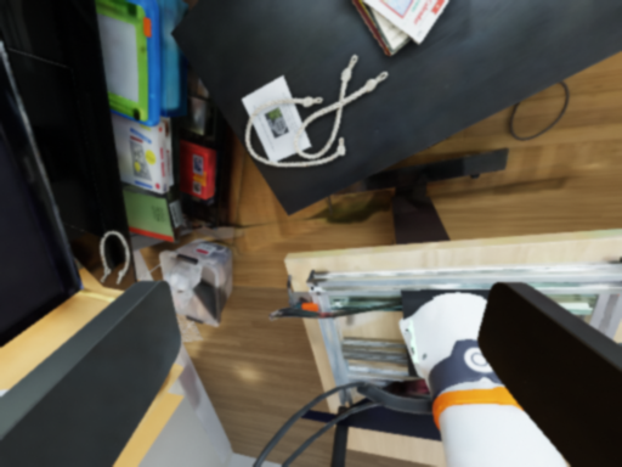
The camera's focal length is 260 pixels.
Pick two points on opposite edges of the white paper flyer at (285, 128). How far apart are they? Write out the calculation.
Physical span ≈ 12.4 cm
Edges: (260, 138), (301, 122)
Span in the image = √((301 − 260)² + (138 − 122)²) = 44 px
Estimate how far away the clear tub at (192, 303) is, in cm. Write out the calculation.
Physical span ≈ 50.1 cm
Edges: (195, 239), (195, 322)
Span in the image = 322 − 239 = 83 px
Depth = focal length × physical span ÷ span in the image = 260 × 50.1 ÷ 83 = 156.9 cm
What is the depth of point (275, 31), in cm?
58.5
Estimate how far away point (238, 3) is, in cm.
57.7
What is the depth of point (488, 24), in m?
0.499
